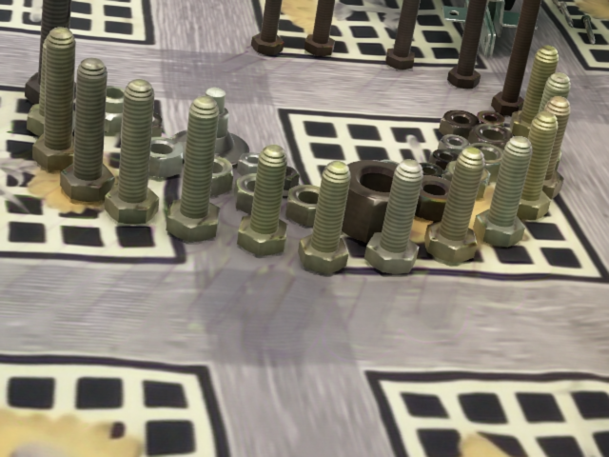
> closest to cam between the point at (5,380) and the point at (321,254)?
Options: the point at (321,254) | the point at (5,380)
the point at (5,380)
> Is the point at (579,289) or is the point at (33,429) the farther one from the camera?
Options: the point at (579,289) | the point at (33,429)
the point at (579,289)
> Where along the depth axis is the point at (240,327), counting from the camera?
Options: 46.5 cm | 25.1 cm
46.5 cm
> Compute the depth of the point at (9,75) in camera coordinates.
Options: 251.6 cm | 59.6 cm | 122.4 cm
59.6 cm
